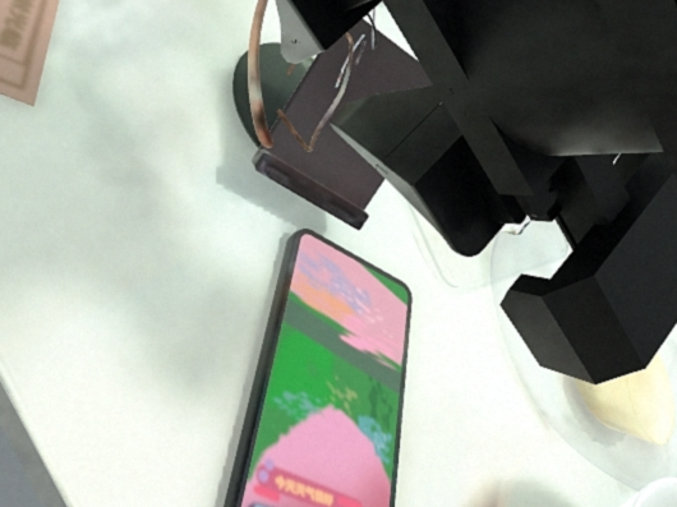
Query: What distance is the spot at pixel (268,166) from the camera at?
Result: Depth: 11.4 inches.
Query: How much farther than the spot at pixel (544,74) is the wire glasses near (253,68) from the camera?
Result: That's about 3.7 inches.
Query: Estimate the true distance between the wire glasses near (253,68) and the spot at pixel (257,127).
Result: 0.9 inches
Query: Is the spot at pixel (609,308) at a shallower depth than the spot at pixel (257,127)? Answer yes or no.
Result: yes
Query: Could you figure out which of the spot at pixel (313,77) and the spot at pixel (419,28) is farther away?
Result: The more distant is the spot at pixel (313,77).
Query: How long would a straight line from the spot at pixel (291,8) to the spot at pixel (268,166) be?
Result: The distance is about 6.1 inches.
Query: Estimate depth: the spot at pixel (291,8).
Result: Maybe 5.4 inches.
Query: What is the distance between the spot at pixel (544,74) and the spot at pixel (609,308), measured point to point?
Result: 2.8 inches
